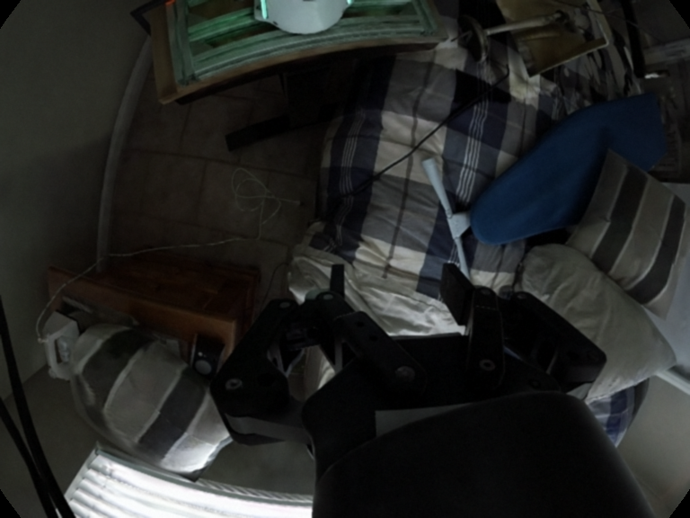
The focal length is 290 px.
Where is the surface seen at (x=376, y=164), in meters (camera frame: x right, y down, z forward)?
(0.072, -0.214, 0.618)

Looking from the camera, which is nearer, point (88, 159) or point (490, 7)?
point (490, 7)

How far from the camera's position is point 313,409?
69 millimetres

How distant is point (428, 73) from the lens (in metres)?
0.549

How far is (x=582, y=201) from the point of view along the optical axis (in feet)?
2.057

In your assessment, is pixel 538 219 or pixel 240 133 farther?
pixel 240 133

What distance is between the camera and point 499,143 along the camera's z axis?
59.6cm

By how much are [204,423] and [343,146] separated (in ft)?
2.332

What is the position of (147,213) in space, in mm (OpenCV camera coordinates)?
(-924, -213, 1108)

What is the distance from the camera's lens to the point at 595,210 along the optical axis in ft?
1.785

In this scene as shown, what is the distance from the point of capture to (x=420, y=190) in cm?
60.2

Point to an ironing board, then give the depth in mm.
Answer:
(555, 163), 586 mm

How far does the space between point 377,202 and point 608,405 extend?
33.00 inches

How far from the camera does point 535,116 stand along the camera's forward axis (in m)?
0.626

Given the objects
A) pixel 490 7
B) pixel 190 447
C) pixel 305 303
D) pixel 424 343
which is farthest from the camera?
pixel 490 7

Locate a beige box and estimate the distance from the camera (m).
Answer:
(559, 35), 0.459 m

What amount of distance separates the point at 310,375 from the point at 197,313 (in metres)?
0.426

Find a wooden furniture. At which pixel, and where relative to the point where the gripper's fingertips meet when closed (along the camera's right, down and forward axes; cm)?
(155,272), offset (-74.2, 4.3, 74.0)

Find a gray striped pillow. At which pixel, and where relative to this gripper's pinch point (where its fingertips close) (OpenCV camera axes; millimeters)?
(181, 433), offset (-372, 357, 280)

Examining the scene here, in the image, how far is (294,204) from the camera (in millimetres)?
1213

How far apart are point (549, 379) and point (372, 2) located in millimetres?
620
